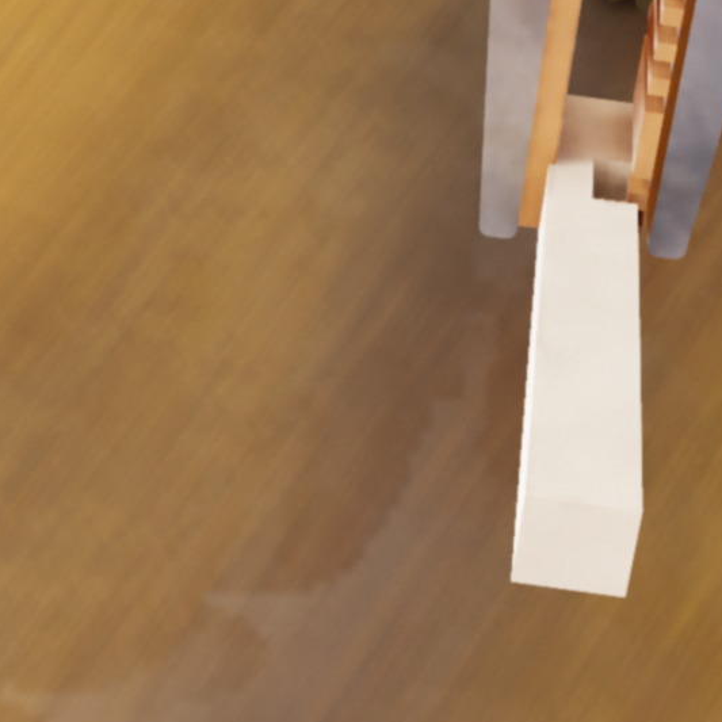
The scene depth at pixel [114, 272] is 50 cm.
The camera sees pixel [661, 583] at a depth of 45 cm.
From the viewpoint of this photo, pixel [705, 244] is 47 cm away.
The nearer to the camera, of pixel [672, 19] and pixel [58, 694], is pixel [672, 19].
From the camera's viewpoint, the closer of pixel [216, 15] and the white rectangular block @ [576, 333] is the white rectangular block @ [576, 333].
Pixel [94, 92] appears at a camera distance of 51 cm.
In the real scene, the white rectangular block @ [576, 333] and pixel [94, 92] are separated by 37 cm, point to point.
